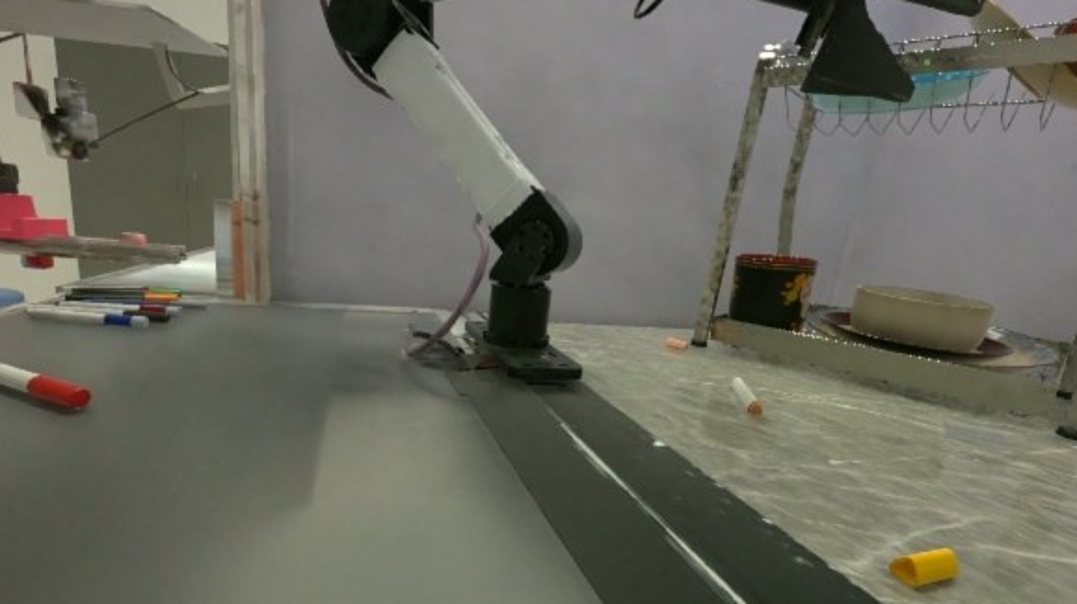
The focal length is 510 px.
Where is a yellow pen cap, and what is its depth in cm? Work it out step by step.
Pixel: (932, 560)
Edges: (892, 574), (957, 561)
Span in pixels = √((957 - 892)² + (574 - 561)²) = 66 px
Actual span ≈ 3.1 cm
Depth = focal length × actual span / span in pixels = 510 × 3.1 / 66 = 24.0 cm
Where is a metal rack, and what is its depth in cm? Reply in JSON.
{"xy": [1010, 398], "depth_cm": 51.5}
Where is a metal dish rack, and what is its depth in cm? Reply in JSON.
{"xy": [793, 77], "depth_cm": 62.3}
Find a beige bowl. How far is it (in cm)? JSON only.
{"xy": [968, 331], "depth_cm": 57.3}
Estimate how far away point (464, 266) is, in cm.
79.3
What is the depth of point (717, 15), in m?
0.81
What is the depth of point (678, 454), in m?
0.34
